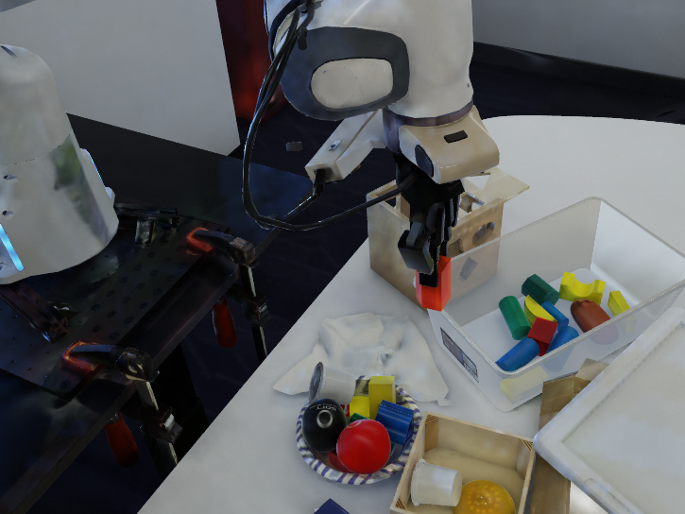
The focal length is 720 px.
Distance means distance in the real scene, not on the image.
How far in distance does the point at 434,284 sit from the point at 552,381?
21.6 cm

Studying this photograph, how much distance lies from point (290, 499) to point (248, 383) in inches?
7.25

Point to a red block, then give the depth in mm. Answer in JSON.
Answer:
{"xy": [441, 292], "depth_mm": 820}

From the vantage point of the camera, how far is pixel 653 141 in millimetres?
1356

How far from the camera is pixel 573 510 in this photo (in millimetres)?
745

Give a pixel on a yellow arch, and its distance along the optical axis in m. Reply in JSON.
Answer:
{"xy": [570, 281], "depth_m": 1.040}

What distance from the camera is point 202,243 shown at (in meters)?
0.937

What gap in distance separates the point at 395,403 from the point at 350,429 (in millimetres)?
78

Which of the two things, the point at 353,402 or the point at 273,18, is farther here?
the point at 353,402

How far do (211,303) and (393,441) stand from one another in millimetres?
275

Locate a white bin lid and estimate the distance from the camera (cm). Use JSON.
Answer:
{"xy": [659, 430], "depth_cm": 82.1}

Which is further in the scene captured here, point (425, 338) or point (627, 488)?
point (425, 338)

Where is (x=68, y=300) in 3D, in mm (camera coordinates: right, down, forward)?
(-326, 52, 889)

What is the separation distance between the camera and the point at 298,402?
95.1 centimetres

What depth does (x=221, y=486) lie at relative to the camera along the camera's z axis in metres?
0.869

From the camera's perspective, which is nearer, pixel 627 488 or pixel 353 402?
pixel 627 488

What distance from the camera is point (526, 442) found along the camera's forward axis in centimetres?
81.0

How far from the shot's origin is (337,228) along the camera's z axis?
2413 millimetres

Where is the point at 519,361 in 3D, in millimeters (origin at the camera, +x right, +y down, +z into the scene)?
(231, 136, 940)

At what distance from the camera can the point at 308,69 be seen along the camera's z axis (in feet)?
1.947

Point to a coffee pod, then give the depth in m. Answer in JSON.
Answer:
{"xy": [436, 480], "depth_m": 0.799}
